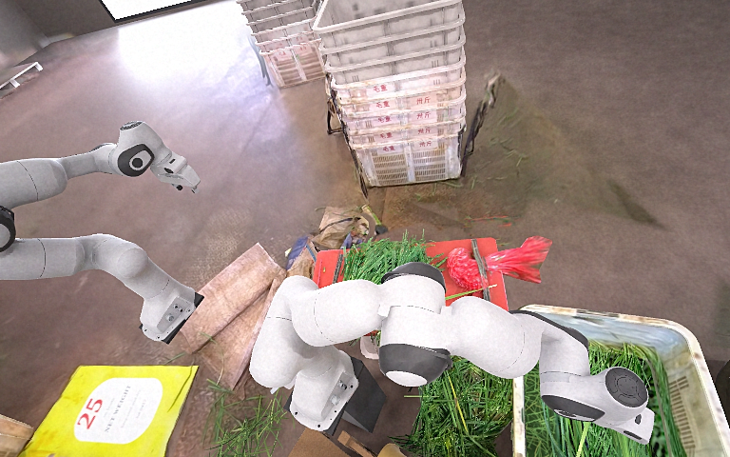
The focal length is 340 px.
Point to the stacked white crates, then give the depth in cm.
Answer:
(397, 162), 197.7 cm

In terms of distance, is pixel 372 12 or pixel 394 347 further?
pixel 372 12

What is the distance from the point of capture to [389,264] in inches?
49.03

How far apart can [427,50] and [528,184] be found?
921mm

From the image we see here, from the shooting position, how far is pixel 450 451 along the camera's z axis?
101.8 centimetres

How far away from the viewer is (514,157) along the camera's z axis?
2.043m

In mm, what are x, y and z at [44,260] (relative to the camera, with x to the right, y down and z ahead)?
(-850, 84, 912)

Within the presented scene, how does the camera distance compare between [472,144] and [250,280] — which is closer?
[250,280]

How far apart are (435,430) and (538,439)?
311mm

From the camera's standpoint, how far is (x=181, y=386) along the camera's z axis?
158.6cm

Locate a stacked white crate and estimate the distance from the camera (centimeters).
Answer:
(376, 65), 154.3 centimeters

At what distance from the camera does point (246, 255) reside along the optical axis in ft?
6.602

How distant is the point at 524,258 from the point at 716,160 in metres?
1.334

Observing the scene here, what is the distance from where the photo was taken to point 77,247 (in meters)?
0.987

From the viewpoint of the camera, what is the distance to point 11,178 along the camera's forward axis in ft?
2.733

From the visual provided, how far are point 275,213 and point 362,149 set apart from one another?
750 millimetres

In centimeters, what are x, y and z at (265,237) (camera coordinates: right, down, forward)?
(-60.9, 5.5, 211.2)

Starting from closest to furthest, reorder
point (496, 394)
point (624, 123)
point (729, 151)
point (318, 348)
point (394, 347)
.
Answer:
point (394, 347) < point (318, 348) < point (496, 394) < point (729, 151) < point (624, 123)

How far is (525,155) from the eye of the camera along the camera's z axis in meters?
2.032
